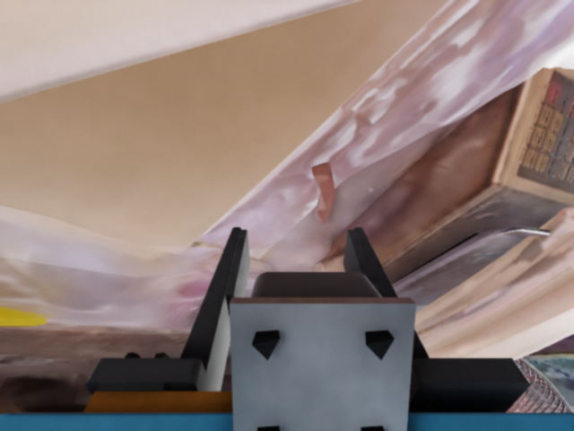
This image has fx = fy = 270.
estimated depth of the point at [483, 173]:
21.2 centimeters
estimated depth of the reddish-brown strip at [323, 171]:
25.9 centimeters
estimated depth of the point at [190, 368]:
7.0 centimeters
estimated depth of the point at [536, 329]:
24.6 centimeters
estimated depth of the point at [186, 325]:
59.9 centimeters
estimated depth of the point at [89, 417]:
5.7 centimeters
